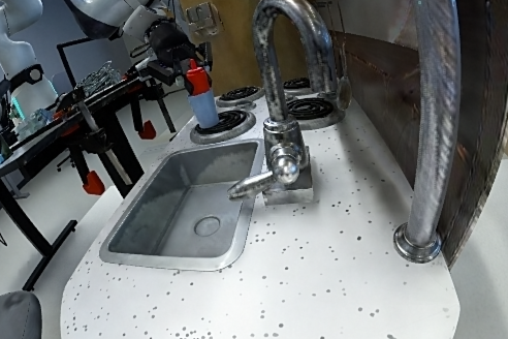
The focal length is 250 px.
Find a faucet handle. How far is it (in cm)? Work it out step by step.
Position in the image: (289, 163)
Edges: (242, 200), (298, 155)
Size in pixels = sqrt((298 - 242)^2 + (200 - 155)^2) = 72 px
True size: about 6.9 cm
Depth = focal length * true size / size in pixels = 250 * 6.9 / 72 = 24.0 cm
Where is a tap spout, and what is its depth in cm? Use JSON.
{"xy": [312, 27], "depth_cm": 12.6}
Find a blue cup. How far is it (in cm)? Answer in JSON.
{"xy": [209, 120], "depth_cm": 43.7}
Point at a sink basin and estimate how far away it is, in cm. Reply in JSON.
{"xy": [197, 217], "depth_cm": 38.5}
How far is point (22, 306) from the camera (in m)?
0.371
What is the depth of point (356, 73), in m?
0.391
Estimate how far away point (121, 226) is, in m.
0.295
